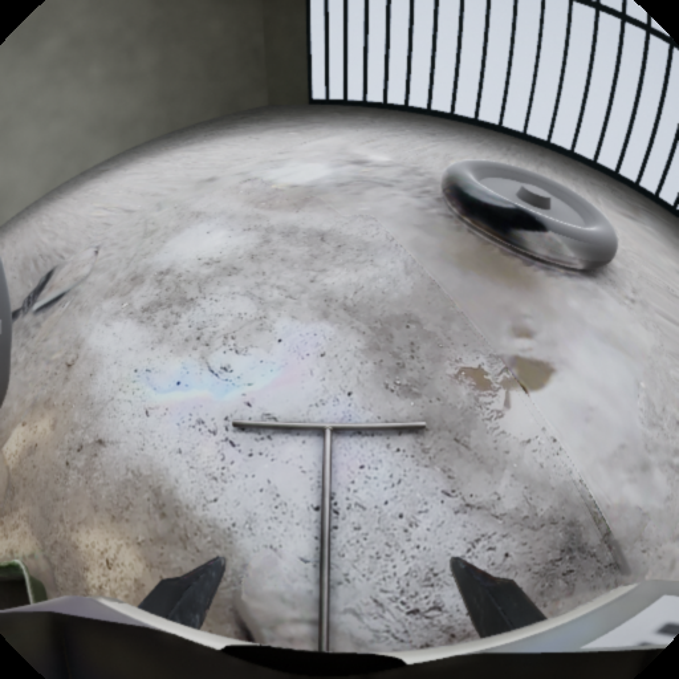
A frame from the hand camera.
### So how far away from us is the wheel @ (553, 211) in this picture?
59.1 centimeters

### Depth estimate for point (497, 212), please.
51.0 centimeters

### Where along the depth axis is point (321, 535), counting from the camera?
22.8 centimeters

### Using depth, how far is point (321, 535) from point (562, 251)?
60.5 centimeters

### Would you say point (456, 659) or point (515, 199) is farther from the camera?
Point (515, 199)

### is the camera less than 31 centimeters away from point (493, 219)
No

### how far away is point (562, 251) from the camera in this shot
46.8 centimeters

